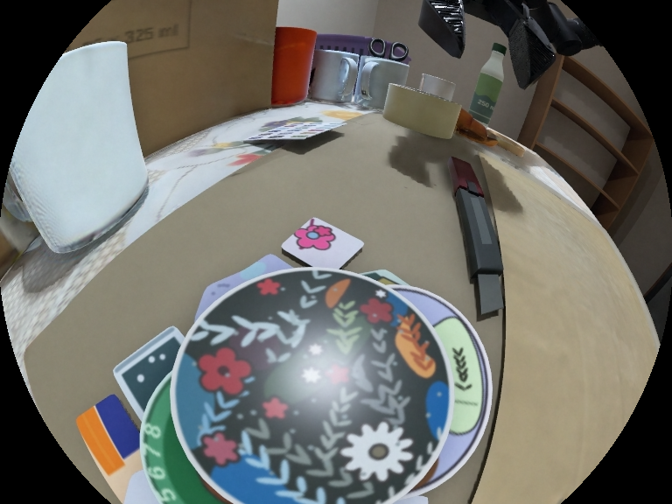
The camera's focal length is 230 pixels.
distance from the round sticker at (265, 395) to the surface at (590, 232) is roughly 32.5cm
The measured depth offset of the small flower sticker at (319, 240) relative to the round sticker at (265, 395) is 4.3cm.
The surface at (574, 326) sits 6.2cm from the camera.
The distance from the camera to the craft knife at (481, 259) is 7.6cm.
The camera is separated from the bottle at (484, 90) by 29.2cm.
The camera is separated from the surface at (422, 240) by 9.0cm.
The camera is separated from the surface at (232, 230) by 8.1cm.
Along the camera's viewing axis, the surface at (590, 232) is 14.8cm out.
